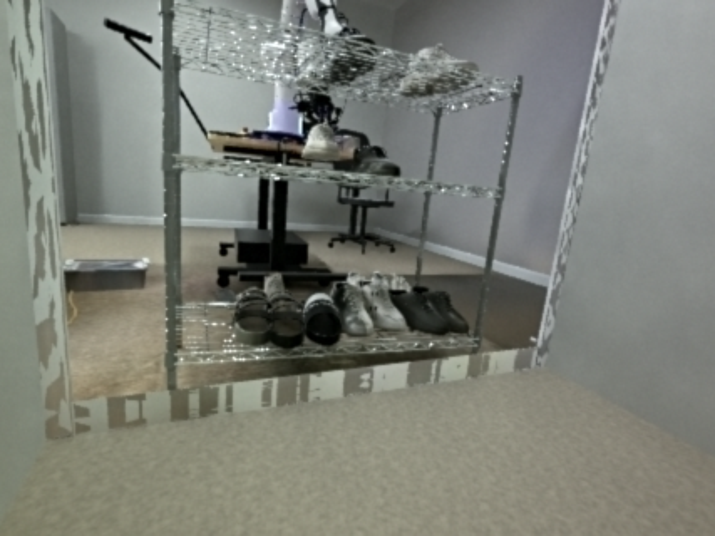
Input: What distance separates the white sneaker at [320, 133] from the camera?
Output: About 1218 mm.
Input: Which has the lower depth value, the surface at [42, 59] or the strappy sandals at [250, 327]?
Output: The surface at [42, 59].
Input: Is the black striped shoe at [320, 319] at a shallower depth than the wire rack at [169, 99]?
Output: No.
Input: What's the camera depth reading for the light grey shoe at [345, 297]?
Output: About 1120 mm.
